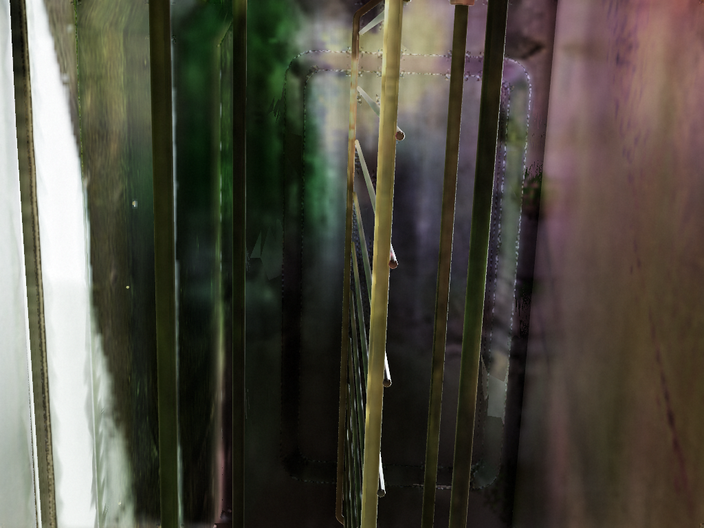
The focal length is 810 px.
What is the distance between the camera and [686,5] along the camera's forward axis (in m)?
0.24

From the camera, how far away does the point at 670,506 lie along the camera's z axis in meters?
0.24

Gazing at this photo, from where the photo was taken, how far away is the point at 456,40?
36.5cm

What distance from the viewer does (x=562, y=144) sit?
15.44 inches

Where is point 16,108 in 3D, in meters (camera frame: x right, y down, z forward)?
(-0.069, -0.032, 0.168)

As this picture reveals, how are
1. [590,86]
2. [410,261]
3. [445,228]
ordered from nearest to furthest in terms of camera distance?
1. [590,86]
2. [445,228]
3. [410,261]

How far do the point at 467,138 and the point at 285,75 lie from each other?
0.338ft

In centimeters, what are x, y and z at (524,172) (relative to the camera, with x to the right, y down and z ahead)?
(9.2, -4.9, 43.5)

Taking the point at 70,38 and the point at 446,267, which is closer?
the point at 70,38

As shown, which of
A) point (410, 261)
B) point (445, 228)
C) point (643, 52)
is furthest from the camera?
point (410, 261)

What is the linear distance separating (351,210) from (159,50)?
203 millimetres

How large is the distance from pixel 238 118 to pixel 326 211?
100mm

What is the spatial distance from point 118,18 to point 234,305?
0.589 ft

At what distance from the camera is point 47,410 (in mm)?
185

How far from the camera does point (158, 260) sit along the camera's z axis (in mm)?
245

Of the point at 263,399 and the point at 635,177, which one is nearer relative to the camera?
the point at 635,177

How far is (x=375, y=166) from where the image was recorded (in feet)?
1.46

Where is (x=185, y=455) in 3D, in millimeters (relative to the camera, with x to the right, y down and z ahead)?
(-72, 83, 353)

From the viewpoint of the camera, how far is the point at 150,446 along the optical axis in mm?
295

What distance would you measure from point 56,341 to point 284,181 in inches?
10.36

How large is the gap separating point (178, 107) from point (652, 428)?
0.20m

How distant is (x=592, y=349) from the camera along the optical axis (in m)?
0.33

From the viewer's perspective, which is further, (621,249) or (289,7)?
(289,7)
